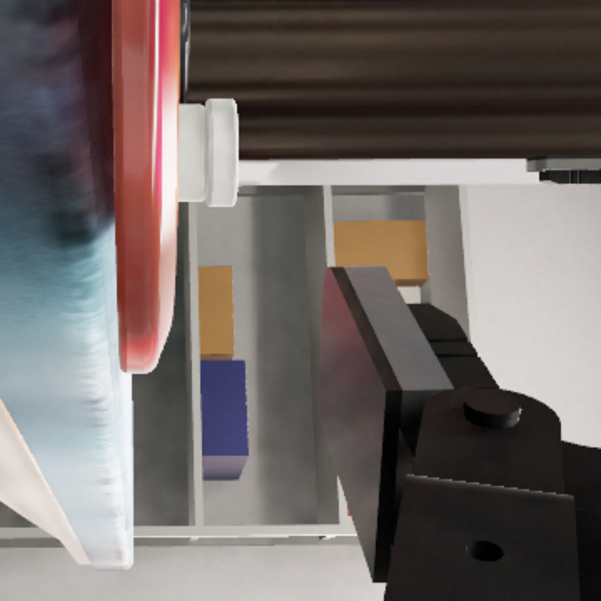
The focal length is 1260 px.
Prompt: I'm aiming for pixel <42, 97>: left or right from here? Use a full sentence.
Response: Relative to the end effector, pixel <42, 97> falls on the left.

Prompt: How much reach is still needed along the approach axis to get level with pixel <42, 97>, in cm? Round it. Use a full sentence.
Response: Depth-wise, along the approach, pixel <42, 97> lies in front of the fingers by 1 cm.

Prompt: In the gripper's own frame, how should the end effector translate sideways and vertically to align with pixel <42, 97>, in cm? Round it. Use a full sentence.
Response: To center pixel <42, 97> on the tool axis, the gripper moves 1 cm left and 3 cm up.

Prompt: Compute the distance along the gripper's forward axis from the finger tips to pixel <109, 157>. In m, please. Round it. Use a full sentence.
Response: Looking down the gripper's axis, the fingertips are behind pixel <109, 157> by 0.04 m.

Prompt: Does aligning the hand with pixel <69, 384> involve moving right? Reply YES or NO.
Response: NO

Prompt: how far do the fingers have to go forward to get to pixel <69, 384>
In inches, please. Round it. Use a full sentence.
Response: Measured along the approach axis, the fingertips are short of pixel <69, 384> by 6 in.

